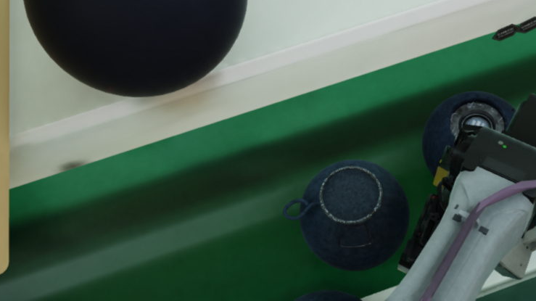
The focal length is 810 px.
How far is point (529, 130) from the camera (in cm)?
73.1
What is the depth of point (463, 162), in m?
0.644
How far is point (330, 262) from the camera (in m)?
0.931
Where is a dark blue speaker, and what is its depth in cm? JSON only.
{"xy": [343, 195], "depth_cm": 91.1}
